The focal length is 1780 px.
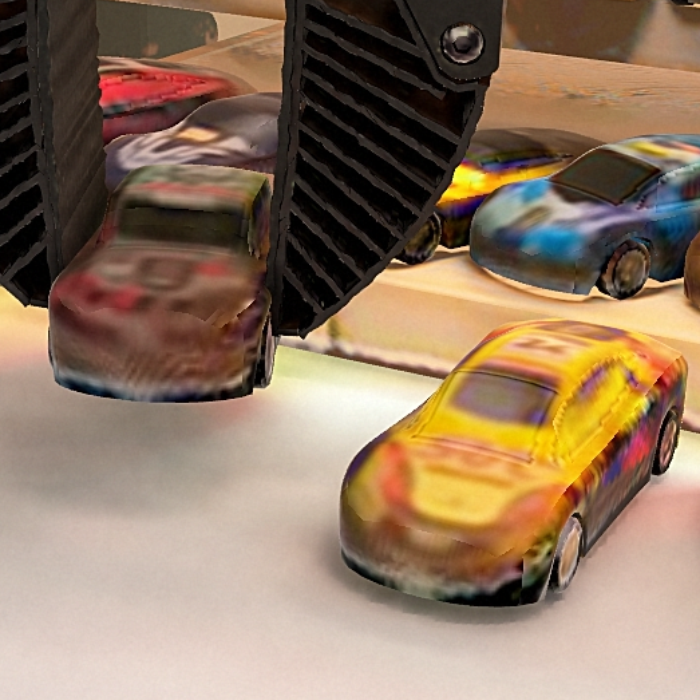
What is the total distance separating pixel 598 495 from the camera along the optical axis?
0.231 metres

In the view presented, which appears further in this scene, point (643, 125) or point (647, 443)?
point (643, 125)

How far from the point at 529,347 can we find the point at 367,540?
39 mm

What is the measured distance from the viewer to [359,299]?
0.294 m

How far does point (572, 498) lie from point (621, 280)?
71mm

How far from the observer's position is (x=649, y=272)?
28.9cm

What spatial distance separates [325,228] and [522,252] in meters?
0.060

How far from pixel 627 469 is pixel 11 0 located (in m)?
0.101

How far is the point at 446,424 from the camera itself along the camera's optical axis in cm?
23.1

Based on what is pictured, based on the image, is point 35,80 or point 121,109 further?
point 121,109

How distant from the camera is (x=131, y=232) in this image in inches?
9.69

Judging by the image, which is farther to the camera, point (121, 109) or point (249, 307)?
point (121, 109)

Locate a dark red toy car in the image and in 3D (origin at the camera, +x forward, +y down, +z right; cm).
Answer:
[185,241], at (24.5, -1.5, -2.3)

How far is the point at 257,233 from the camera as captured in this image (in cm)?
24.9

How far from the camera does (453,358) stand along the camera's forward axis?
29.0 cm

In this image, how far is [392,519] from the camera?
221 millimetres

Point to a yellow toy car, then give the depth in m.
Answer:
(432, 503), 0.221 m

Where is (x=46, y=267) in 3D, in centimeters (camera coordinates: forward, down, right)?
(25.2, -1.2, -4.3)

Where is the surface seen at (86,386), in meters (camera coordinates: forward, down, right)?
(0.233, 0.005, -0.035)
